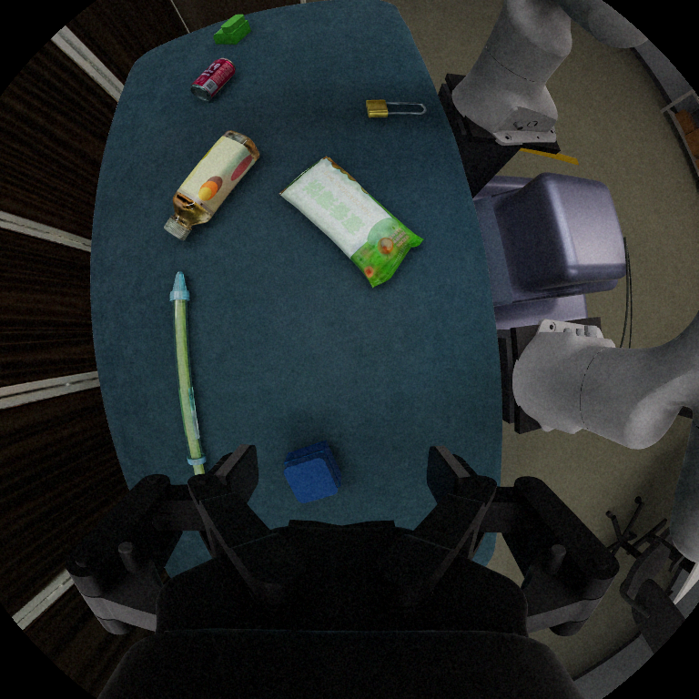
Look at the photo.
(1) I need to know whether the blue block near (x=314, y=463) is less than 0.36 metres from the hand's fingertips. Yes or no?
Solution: Yes.
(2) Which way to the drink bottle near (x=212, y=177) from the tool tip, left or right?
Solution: Left.
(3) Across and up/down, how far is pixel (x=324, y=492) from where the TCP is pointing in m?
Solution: Left 0.026 metres, then down 0.152 metres.
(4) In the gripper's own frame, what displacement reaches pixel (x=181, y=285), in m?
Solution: Left 0.241 metres, then up 0.135 metres, then forward 0.257 metres.
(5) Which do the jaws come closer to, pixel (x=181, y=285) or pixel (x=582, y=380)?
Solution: Pixel (x=582, y=380).
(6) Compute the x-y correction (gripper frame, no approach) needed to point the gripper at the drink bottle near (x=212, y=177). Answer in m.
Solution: Left 0.187 metres, then up 0.287 metres.
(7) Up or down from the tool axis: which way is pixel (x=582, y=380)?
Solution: Up.
